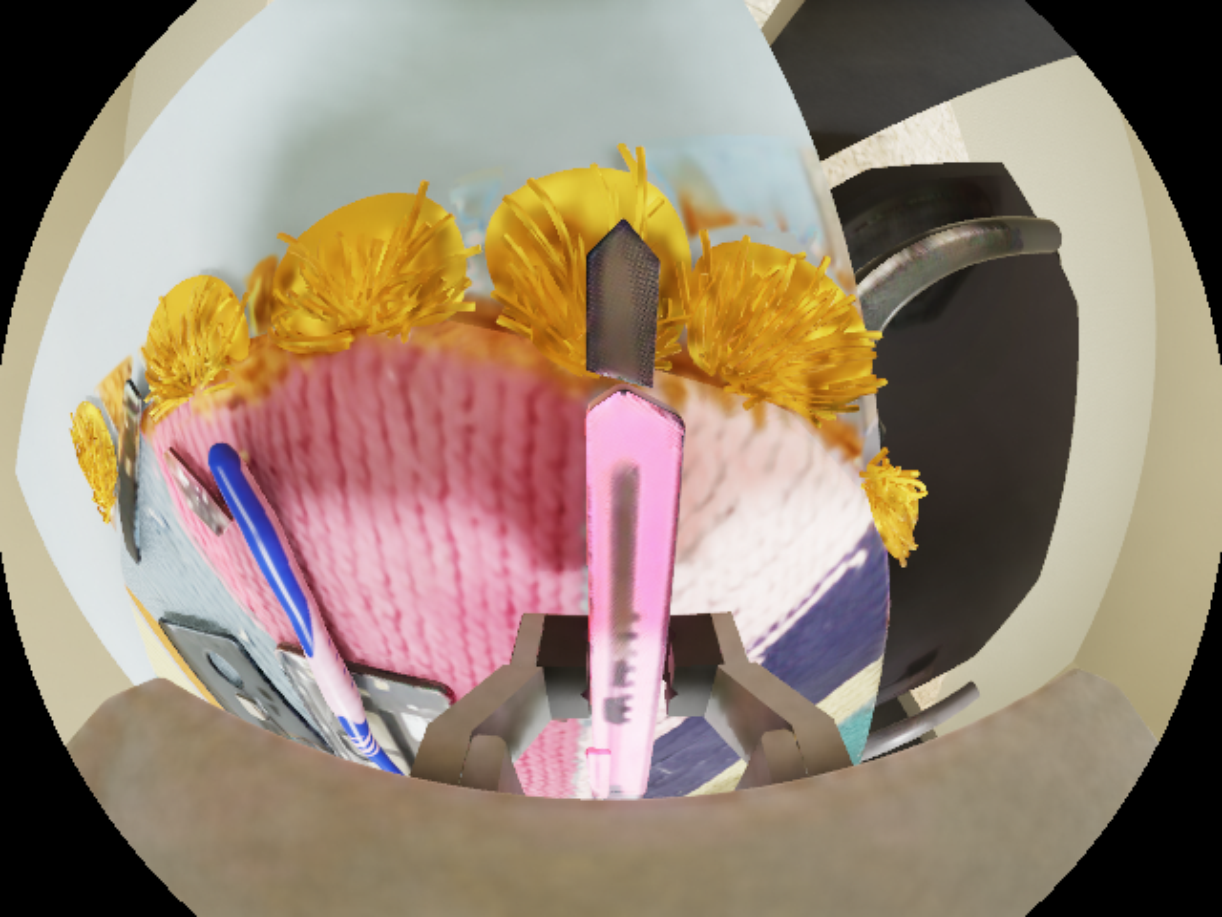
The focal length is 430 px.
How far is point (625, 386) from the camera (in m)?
0.066
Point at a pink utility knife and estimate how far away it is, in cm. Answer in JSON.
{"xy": [642, 484], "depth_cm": 6.9}
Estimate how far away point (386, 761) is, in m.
0.122
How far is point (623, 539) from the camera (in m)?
0.073
